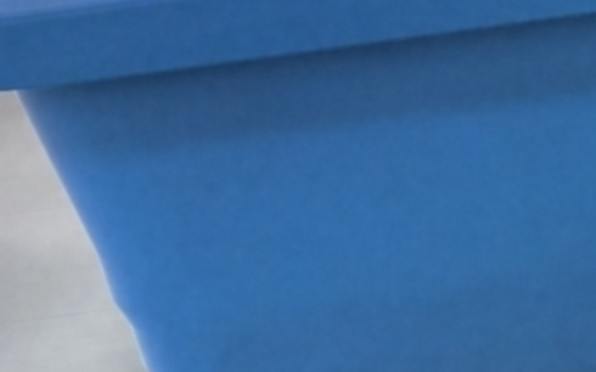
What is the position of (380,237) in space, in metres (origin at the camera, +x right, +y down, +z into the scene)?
(0.011, 0.007, 0.529)

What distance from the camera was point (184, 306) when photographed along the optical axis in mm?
539

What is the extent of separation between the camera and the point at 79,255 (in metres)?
0.64

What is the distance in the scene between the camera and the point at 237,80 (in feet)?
1.70

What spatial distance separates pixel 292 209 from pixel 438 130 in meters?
0.03

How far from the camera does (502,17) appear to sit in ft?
1.61

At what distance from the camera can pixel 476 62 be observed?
511mm

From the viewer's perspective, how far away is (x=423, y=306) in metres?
0.54

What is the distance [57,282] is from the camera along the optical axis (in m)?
0.63

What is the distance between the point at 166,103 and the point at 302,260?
31mm

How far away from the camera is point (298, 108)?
1.701 ft

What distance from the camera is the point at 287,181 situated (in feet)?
1.73

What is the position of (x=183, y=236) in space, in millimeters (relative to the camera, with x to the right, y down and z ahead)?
(-16, 7, 533)

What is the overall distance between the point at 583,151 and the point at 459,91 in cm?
1.9

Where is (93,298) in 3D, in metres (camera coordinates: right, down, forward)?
(-0.034, 0.018, 0.620)
